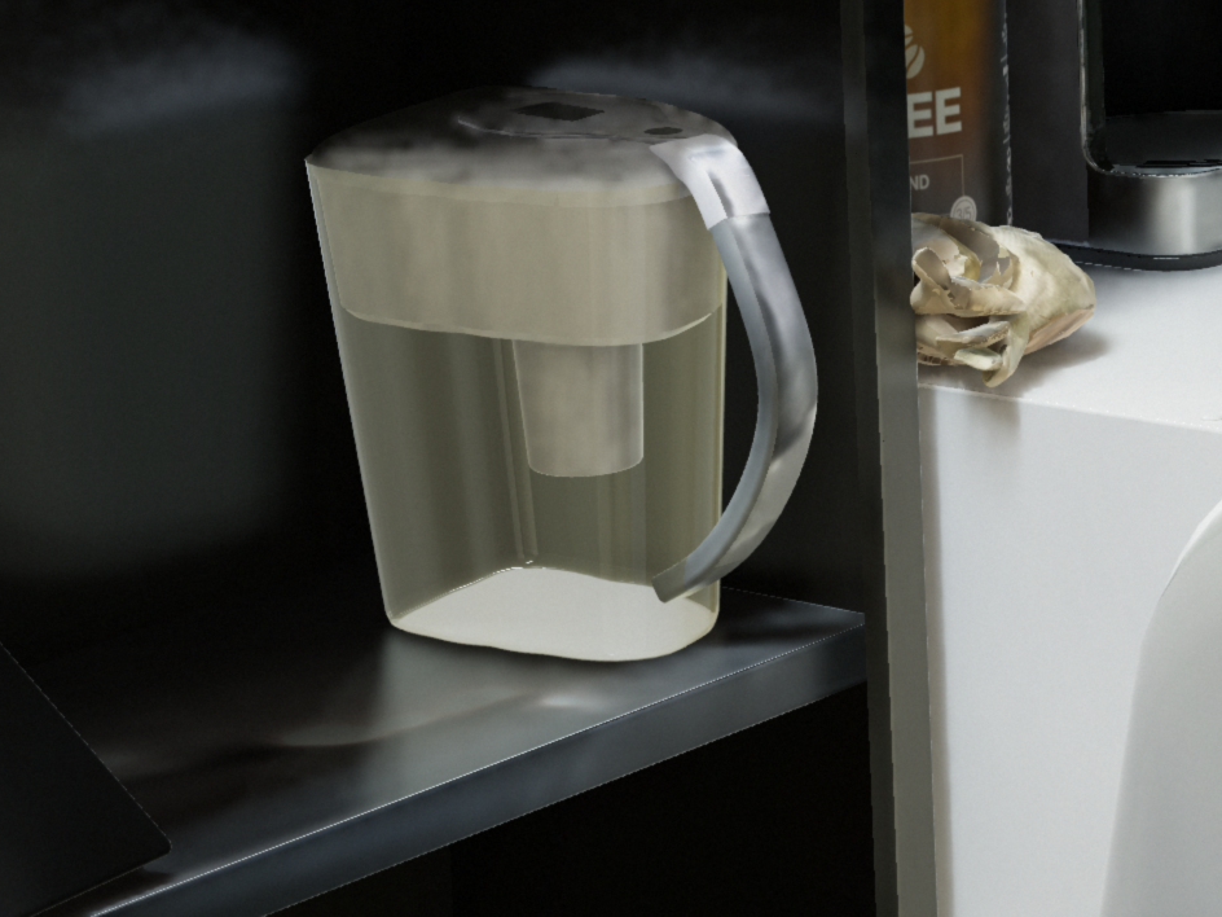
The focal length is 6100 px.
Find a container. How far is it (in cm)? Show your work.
Position in the image: (497, 387)
Edges: (548, 190), (630, 660)
Size in the image = sqrt((630 - 548)^2 + (660 - 190)^2) = 477 px
True size ≈ 21.9 cm
Depth = focal length * true size / size in the image = 6100 * 21.9 / 477 = 280.1 cm
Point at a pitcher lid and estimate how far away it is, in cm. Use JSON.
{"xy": [548, 158], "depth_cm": 267.6}
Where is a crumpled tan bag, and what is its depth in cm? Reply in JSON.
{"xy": [988, 315], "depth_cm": 273.4}
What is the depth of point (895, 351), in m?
2.72
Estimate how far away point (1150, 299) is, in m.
2.92
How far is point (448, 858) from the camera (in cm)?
300.0
